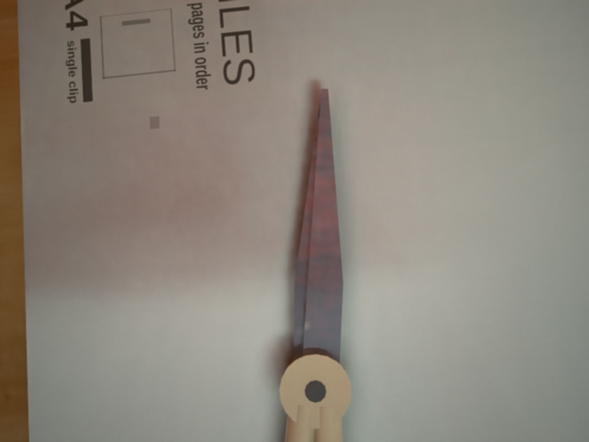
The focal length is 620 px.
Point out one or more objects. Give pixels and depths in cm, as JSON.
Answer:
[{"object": "beige handled scissors", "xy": [312, 401], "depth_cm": 17.1}]

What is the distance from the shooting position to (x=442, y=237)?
0.609 feet

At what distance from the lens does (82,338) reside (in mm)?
185

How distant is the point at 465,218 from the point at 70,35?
0.448ft

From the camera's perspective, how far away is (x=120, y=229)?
0.622 feet

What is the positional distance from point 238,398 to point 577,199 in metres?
0.12

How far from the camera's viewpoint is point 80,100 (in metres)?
0.20

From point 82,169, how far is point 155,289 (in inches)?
1.73

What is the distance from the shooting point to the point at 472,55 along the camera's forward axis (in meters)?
0.19

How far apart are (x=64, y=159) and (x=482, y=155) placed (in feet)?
0.42

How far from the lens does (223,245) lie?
0.19m

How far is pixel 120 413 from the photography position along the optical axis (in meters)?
0.18

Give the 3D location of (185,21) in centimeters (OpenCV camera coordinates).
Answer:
(-3.5, -6.3, 19.8)

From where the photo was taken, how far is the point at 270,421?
7.08 inches

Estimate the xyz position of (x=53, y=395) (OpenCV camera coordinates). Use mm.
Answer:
(-71, 51, 183)
